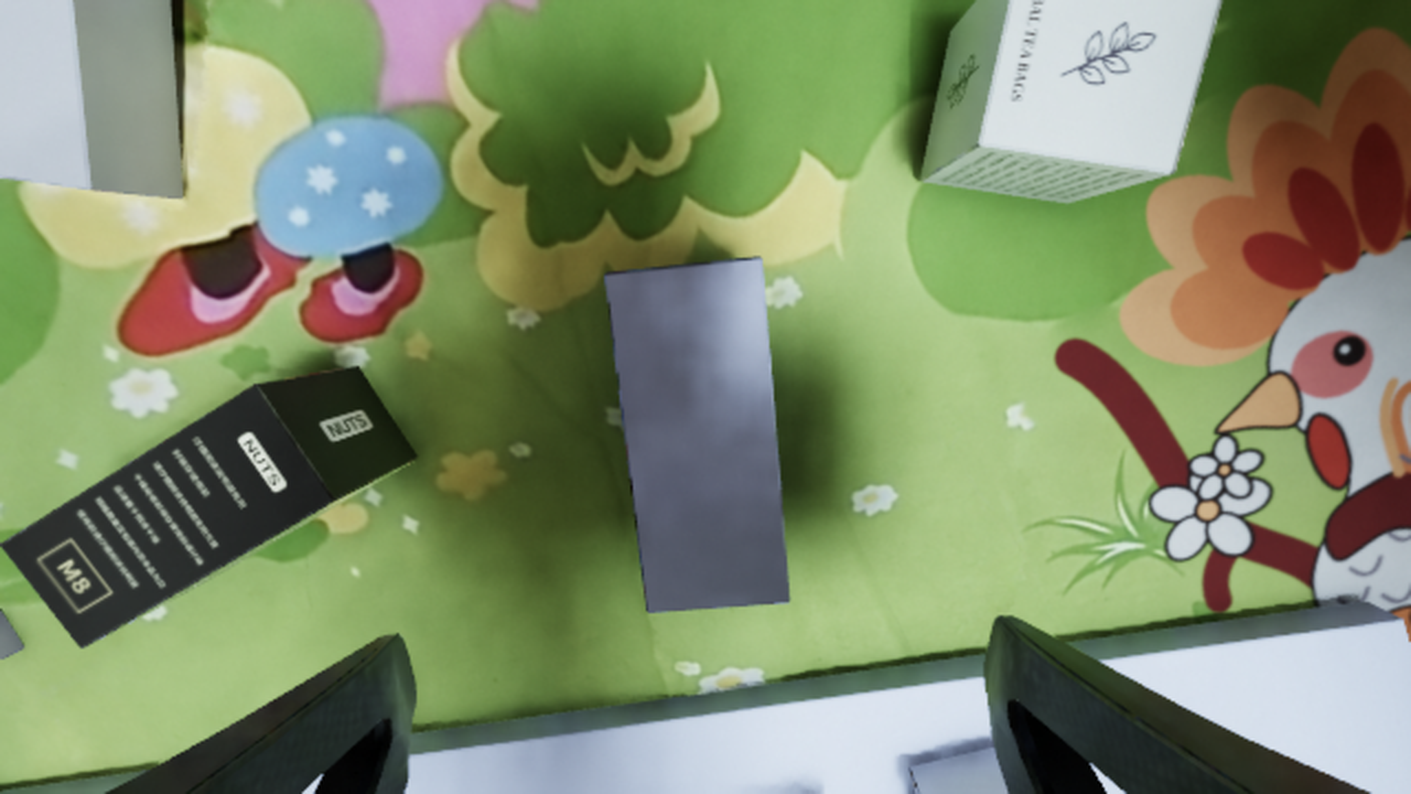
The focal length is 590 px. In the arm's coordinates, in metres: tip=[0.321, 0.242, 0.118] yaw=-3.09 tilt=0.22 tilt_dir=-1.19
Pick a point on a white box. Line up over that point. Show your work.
White box: pixel (708, 523)
Spot straight below the gripper: (708, 545)
Gap right in the image: about -0.001 m
Gap up in the image: about 0.005 m
Image right, in the arm's axes = (cos(yaw), sin(yaw)) = (cos(-3.09), sin(-3.09)) = (-0.999, -0.052)
Image up, in the arm's axes = (-sin(yaw), cos(yaw)) = (0.052, -0.999)
Move = gap right * image right + gap up * image up = -0.001 * (-0.999, -0.052) + 0.005 * (0.052, -0.999) = (0.001, -0.005) m
New position = tip + move = (0.321, 0.242) + (0.001, -0.005) = (0.322, 0.237) m
Length of the move = sqrt(0.001^2 + (-0.005)^2) = 0.005 m
Lined up to begin with (within 0.02 m)? 0.005 < 0.02, so yes
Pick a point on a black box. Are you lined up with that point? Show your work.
Black box: pixel (124, 528)
Spot straight below the gripper: (708, 545)
Gap right in the image: about -0.146 m
Gap up in the image: about 0.004 m
Image right, in the arm's axes = (cos(yaw), sin(yaw)) = (cos(-3.09), sin(-3.09)) = (-0.999, -0.052)
Image up, in the arm's axes = (-sin(yaw), cos(yaw)) = (0.052, -0.999)
Move = gap right * image right + gap up * image up = -0.146 * (-0.999, -0.052) + 0.004 * (0.052, -0.999) = (0.146, 0.004) m
New position = tip + move = (0.321, 0.242) + (0.146, 0.004) = (0.467, 0.246) m
Length of the move = sqrt(0.146^2 + 0.004^2) = 0.146 m
Lined up (within 0.02 m)? 0.146 >= 0.02, so no
